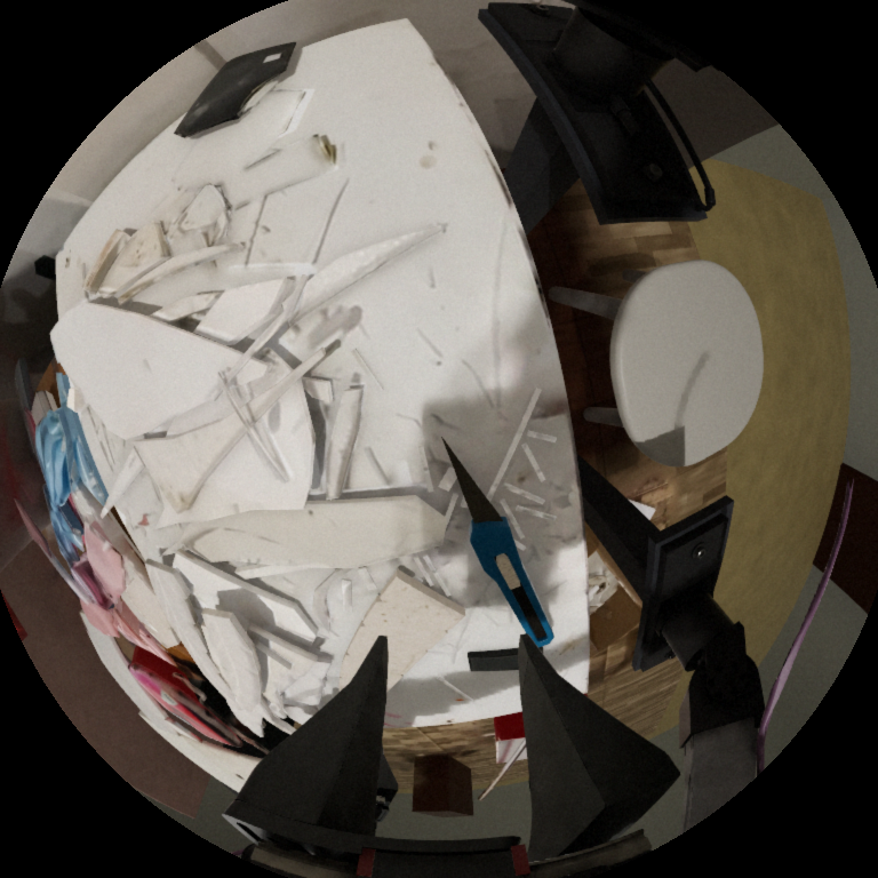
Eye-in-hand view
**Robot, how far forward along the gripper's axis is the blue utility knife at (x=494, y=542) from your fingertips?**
8.5 centimetres.

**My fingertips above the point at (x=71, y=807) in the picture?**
Yes.

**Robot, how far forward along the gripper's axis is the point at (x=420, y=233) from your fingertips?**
4.7 centimetres.

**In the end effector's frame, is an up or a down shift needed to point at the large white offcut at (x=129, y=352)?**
Up.

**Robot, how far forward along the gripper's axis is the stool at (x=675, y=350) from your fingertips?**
20.0 centimetres.

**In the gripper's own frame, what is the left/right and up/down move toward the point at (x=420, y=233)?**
1.6 centimetres left, then 19.6 centimetres up.

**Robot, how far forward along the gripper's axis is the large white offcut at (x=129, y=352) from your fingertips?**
4.6 centimetres.

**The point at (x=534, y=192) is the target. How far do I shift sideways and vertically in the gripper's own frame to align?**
9.6 centimetres right, then 34.7 centimetres up.

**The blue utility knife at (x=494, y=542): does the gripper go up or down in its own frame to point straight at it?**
Up.

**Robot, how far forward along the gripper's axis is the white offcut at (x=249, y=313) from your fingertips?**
5.0 centimetres.

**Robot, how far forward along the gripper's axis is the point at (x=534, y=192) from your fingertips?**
16.5 centimetres.

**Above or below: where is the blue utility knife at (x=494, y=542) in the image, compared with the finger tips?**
Above.

